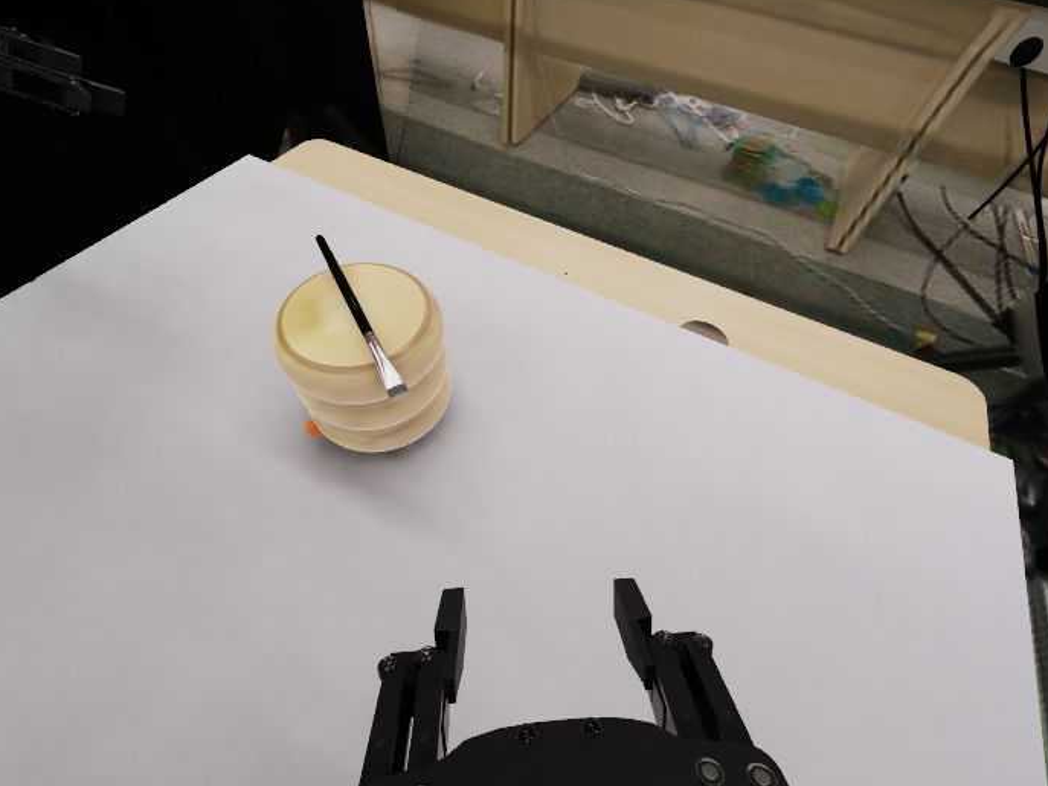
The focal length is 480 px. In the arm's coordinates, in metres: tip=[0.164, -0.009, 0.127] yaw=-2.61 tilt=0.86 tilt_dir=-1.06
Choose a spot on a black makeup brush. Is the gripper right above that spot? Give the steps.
Black makeup brush: at (385, 365)
Where the gripper would land: (522, 653)
Gap right in the image ~ -0.076 m
Gap up in the image ~ 0.132 m
Image right, in the arm's axes = (cos(yaw), sin(yaw)) = (cos(-2.61), sin(-2.61)) = (-0.862, -0.507)
Image up, in the arm's axes = (-sin(yaw), cos(yaw)) = (0.507, -0.862)
Move = gap right * image right + gap up * image up = -0.076 * (-0.862, -0.507) + 0.132 * (0.507, -0.862) = (0.132, -0.075) m
Target = tip + move = (0.164, -0.009) + (0.132, -0.075) = (0.296, -0.084) m
Distance to move = sqrt(0.132**2 + (-0.075)**2) = 0.152 m
Lined up (within 0.02 m)? 0.152 >= 0.02, so no
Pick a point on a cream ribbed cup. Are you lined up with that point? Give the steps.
Cream ribbed cup: at (307, 335)
Where the gripper would land: (522, 653)
Gap right in the image ~ -0.124 m
Gap up in the image ~ 0.158 m
Image right, in the arm's axes = (cos(yaw), sin(yaw)) = (cos(-2.61), sin(-2.61)) = (-0.862, -0.507)
Image up, in the arm's axes = (-sin(yaw), cos(yaw)) = (0.507, -0.862)
Move = gap right * image right + gap up * image up = -0.124 * (-0.862, -0.507) + 0.158 * (0.507, -0.862) = (0.187, -0.073) m
Target = tip + move = (0.164, -0.009) + (0.187, -0.073) = (0.351, -0.082) m
Distance to move = sqrt(0.187**2 + (-0.073)**2) = 0.201 m
Lined up (within 0.02 m)? 0.201 >= 0.02, so no
